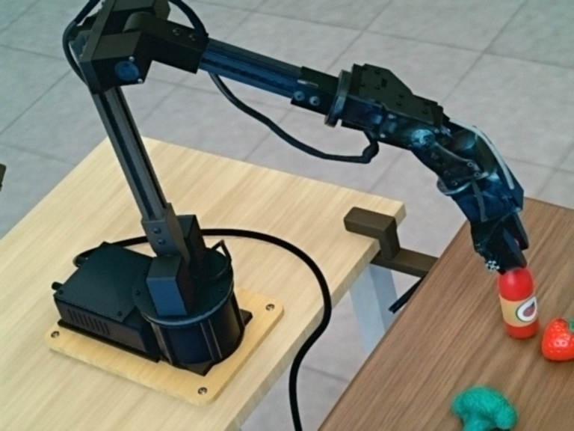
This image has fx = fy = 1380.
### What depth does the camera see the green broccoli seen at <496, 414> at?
1.21m

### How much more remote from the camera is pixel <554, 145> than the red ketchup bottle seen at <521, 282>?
1.36m

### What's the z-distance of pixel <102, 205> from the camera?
1.60m

